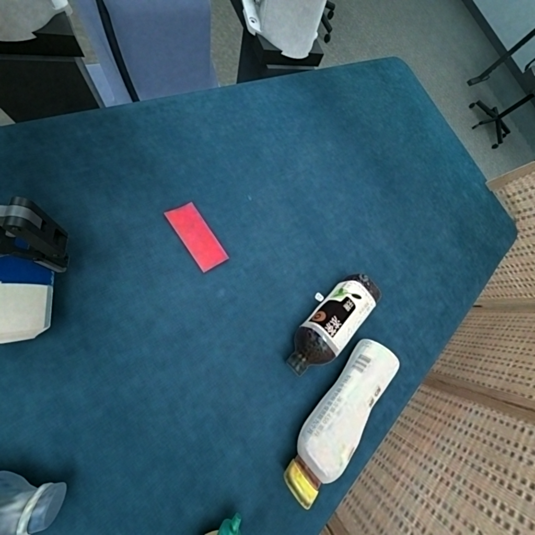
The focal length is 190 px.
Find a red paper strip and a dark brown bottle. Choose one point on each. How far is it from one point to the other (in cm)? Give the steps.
Red paper strip: at (193, 228), depth ≈ 29.9 cm
Dark brown bottle: at (337, 315), depth ≈ 28.1 cm
Difference in the image plane ≈ 26.1 cm
Depth difference = 29.9 - 28.1 = 1.8 cm
Straight-line distance = √(difference in the image plane² + depth difference²) = √(26.1² + 1.8²) = 26.2 cm
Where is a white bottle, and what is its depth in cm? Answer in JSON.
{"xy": [341, 426], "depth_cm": 24.6}
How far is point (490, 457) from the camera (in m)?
0.406
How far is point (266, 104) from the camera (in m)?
0.405
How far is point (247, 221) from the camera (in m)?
0.333
